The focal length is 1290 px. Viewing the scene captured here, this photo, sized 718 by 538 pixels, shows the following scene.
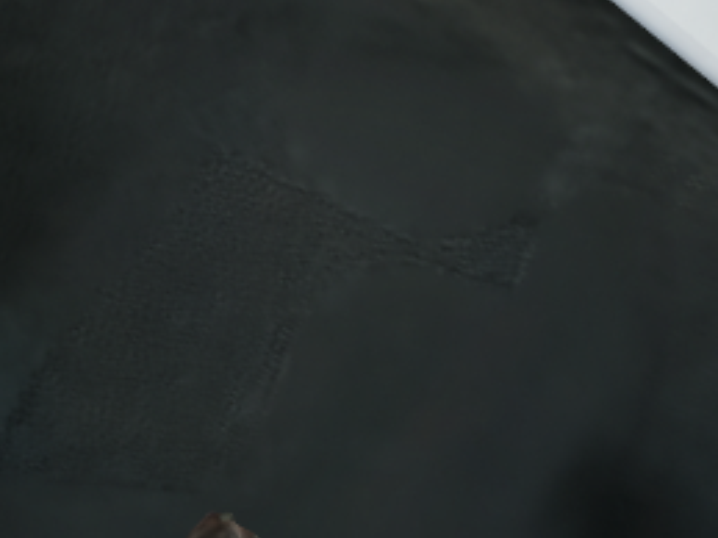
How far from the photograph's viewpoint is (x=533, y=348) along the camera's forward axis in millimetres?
206

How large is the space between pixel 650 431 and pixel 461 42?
0.070m

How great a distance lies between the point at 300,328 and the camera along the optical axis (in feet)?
0.691

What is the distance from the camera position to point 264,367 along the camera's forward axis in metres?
0.213

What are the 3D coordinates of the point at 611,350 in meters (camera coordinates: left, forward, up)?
(-0.041, 0.205, -0.013)

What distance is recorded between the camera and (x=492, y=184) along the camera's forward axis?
0.660 feet

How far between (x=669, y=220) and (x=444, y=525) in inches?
2.46

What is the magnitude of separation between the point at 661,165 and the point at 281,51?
0.203ft

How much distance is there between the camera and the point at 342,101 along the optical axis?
20.1cm

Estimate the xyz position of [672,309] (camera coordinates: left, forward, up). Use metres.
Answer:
(-0.050, 0.202, -0.007)

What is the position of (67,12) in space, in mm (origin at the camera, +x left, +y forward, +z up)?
(45, 203, 40)

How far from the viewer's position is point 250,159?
205mm

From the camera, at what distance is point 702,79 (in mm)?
193

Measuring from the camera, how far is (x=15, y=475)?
222 mm

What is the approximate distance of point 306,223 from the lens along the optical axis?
0.206 metres
